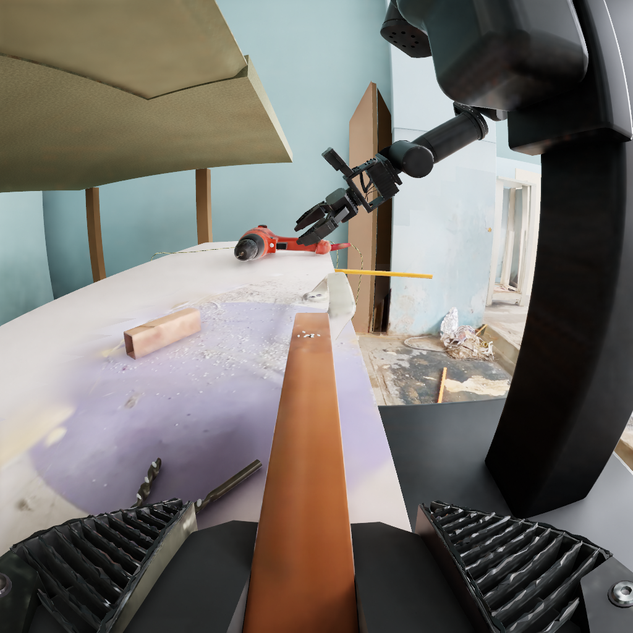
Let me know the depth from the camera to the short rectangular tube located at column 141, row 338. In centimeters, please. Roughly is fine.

22

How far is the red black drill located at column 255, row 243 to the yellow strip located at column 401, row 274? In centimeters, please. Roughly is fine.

36

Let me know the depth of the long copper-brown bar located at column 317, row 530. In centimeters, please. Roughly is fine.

5

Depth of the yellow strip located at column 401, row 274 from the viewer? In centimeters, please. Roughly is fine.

75

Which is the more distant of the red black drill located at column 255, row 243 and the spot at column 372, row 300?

spot at column 372, row 300

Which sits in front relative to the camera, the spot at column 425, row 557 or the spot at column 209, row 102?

spot at column 425, row 557

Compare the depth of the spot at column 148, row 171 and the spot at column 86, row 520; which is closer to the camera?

spot at column 86, row 520

